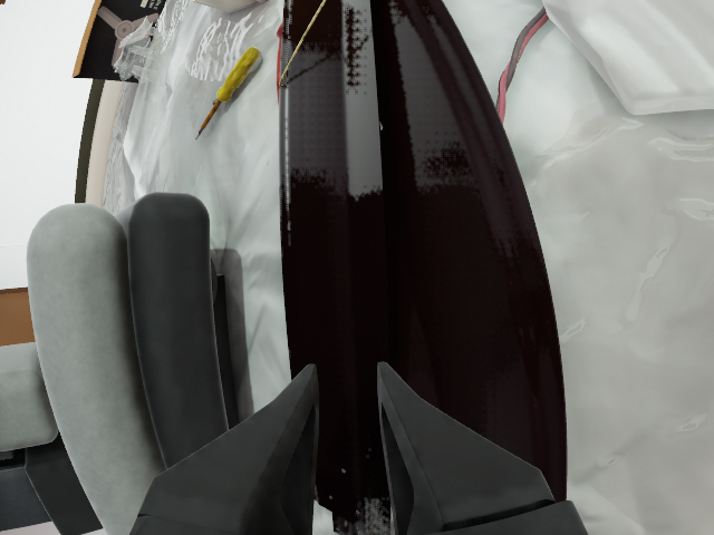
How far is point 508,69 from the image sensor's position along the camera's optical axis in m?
0.138

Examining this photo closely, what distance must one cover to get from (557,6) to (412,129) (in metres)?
0.103

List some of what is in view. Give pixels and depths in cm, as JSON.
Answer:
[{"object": "reddish wire", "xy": [500, 107], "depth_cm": 14.4}, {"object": "crumpled clear plastic film", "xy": [140, 47], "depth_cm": 48.2}, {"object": "crinkled sheet", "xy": [216, 38], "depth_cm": 33.4}, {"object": "yellow-handled screwdriver", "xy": [235, 80], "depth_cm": 29.2}]

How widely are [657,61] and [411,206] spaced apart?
5.60 inches

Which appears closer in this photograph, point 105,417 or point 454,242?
point 454,242

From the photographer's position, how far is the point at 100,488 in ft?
0.529

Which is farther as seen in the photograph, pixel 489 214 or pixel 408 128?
pixel 408 128

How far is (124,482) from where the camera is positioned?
0.571ft

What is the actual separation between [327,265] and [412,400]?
0.454ft

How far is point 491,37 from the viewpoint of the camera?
0.471ft

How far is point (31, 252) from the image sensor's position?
0.477ft

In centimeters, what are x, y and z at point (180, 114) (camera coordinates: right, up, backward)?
(-27.9, 24.2, -42.9)

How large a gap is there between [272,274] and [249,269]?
39 mm

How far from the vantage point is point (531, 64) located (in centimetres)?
13.3

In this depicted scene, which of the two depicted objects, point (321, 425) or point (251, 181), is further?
point (251, 181)

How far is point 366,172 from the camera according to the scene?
169 mm

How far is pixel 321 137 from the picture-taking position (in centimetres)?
19.8

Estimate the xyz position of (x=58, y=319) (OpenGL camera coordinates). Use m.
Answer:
(-0.198, -0.034, -0.153)
